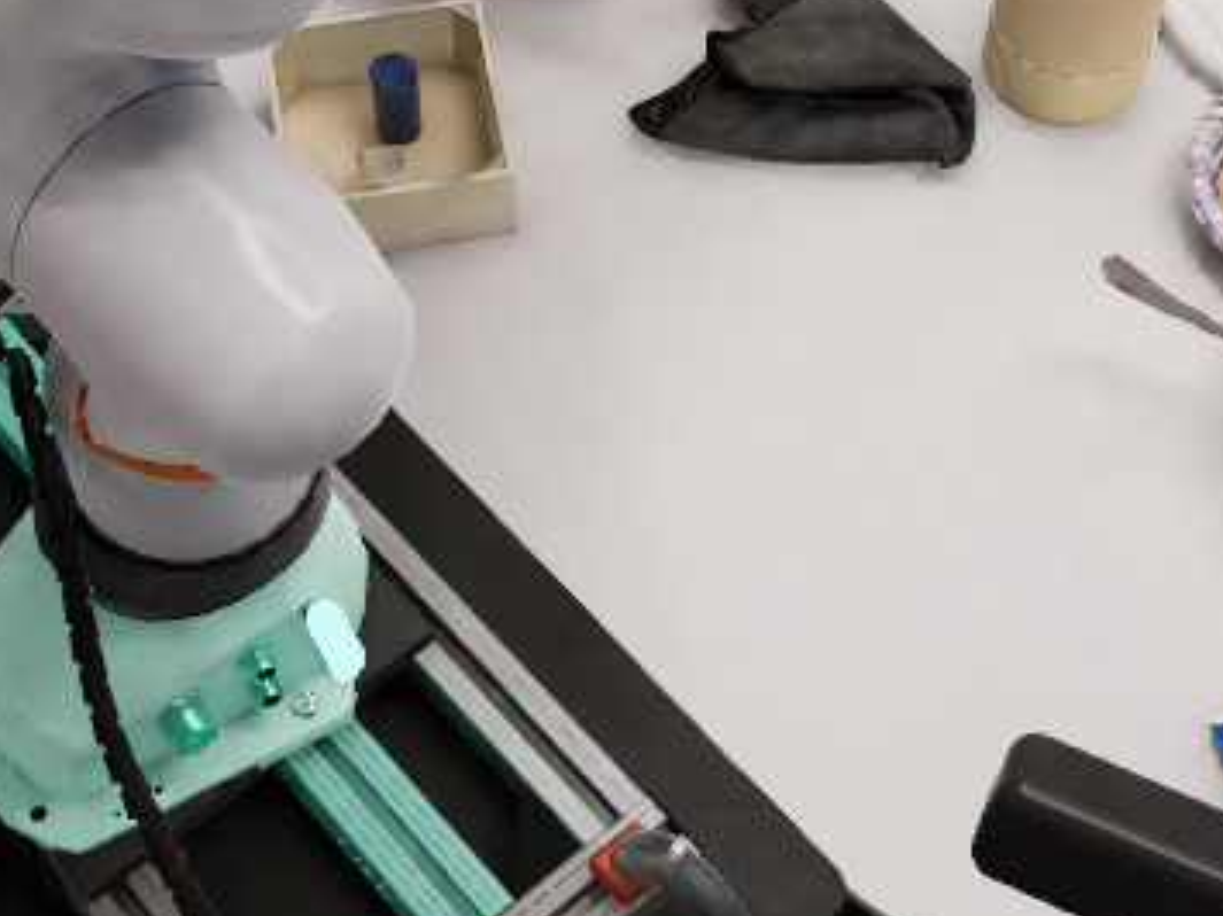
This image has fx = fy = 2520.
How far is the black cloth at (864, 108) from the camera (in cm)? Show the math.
Actual size ≈ 16.8 cm
Edges: (706, 34), (968, 158)
Size in the image = sqrt((968 - 706)^2 + (158 - 34)^2) = 290 px
Depth = focal length * actual size / size in the image = 2520 * 16.8 / 290 = 146.0 cm
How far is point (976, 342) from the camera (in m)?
1.42
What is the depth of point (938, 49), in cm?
152.2
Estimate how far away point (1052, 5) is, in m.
1.40
